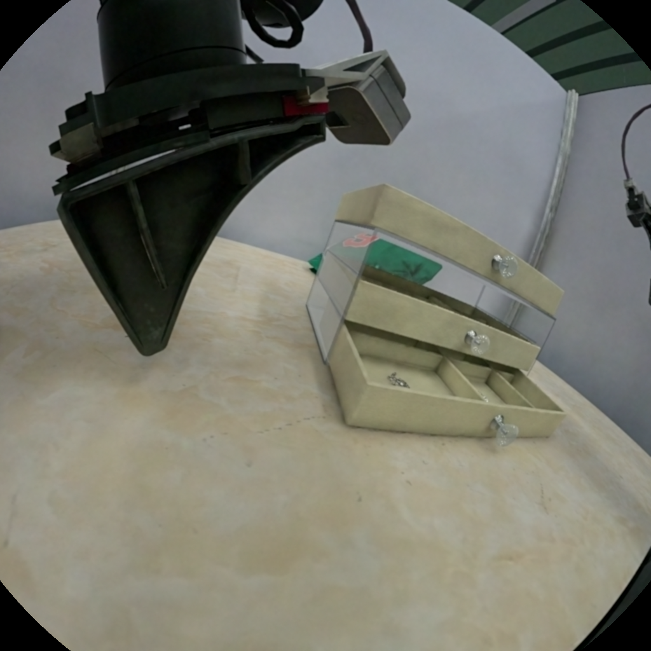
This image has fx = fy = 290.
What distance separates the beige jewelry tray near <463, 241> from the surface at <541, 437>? 19.9 cm.
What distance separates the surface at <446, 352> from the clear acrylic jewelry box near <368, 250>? 17.8 cm.
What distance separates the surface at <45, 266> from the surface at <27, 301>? 8.7 cm.
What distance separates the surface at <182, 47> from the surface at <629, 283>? 84.7 cm.
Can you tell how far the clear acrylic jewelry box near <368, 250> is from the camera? 18.0 cm.
